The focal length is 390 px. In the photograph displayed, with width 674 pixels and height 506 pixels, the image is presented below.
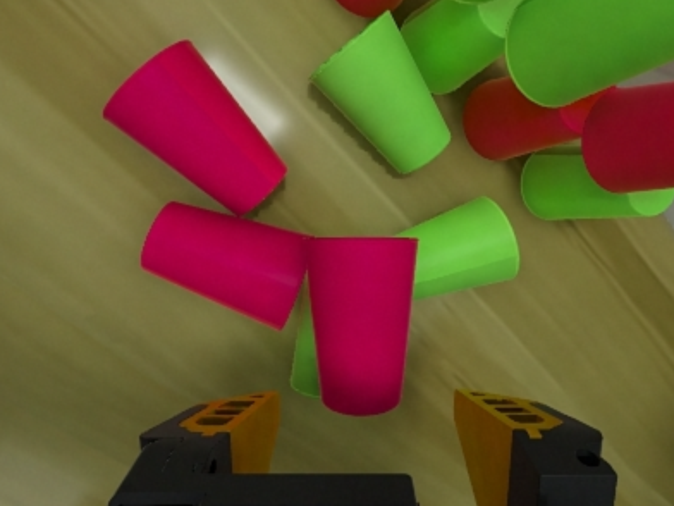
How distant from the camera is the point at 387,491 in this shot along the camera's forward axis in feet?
0.307

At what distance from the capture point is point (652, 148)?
0.577ft

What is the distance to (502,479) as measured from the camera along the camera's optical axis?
0.416 feet

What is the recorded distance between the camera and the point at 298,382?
0.797 feet

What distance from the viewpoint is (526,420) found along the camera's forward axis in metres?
0.134

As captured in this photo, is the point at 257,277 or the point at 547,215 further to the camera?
the point at 547,215

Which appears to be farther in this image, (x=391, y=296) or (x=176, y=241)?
(x=176, y=241)

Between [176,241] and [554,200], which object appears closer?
[176,241]

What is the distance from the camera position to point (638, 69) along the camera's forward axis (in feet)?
0.497

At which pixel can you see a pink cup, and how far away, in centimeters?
(355, 358), 18.7 centimeters

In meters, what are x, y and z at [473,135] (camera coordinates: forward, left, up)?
(0.274, -0.099, 0.086)

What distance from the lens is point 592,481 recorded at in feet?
0.333

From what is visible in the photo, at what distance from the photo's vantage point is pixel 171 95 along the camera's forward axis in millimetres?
188

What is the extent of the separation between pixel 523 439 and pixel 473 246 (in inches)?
5.62

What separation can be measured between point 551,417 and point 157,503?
11.6cm

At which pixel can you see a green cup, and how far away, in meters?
(406, 135), 0.229 meters

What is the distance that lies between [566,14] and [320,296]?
0.165 meters

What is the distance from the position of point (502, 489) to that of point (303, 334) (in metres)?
0.140

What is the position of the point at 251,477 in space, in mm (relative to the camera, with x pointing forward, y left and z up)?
(99, 20, -53)
